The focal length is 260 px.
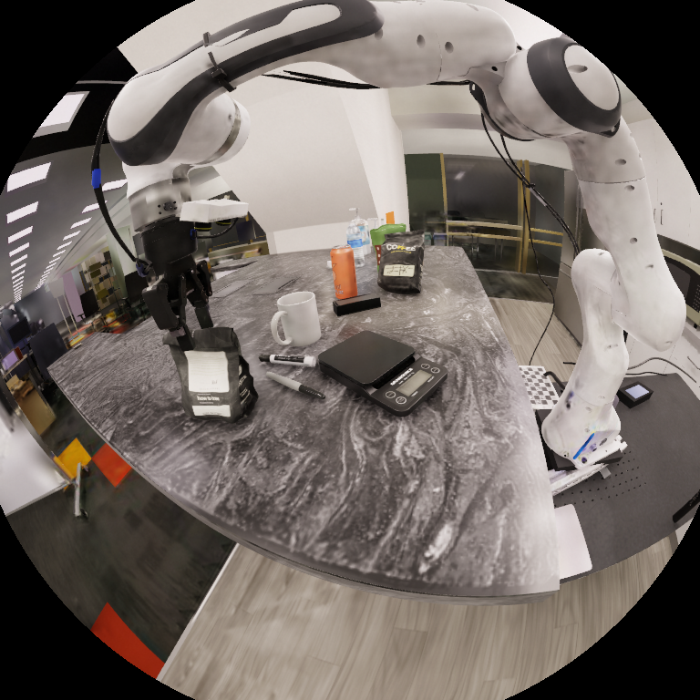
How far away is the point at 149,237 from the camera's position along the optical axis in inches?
9.22

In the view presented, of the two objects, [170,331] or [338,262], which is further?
[338,262]

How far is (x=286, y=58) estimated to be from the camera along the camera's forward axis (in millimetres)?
107

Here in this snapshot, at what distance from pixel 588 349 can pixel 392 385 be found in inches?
13.98

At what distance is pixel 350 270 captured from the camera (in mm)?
712

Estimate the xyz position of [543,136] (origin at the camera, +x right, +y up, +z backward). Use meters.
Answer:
(0.224, 0.247, -0.172)

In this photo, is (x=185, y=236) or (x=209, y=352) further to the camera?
(x=209, y=352)

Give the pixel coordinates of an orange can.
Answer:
(341,283)

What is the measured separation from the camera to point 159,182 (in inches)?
8.09

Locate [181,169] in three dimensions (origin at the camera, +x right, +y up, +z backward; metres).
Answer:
(-0.206, 0.220, -0.223)

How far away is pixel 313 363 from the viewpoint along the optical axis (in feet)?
1.570

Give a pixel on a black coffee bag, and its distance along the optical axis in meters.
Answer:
(397, 263), 0.732 meters

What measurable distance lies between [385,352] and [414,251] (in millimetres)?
418

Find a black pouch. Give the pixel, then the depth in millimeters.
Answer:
(202,377), 369 millimeters

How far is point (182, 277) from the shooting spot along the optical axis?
0.287m

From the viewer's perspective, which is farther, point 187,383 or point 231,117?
point 187,383

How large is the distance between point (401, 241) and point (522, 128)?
1.949 ft

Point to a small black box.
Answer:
(346, 303)

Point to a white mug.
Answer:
(297, 310)

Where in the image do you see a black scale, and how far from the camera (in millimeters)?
(388, 380), 406 millimeters

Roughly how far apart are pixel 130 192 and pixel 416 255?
692 mm

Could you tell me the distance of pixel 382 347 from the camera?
0.457 metres

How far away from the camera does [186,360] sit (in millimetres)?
365
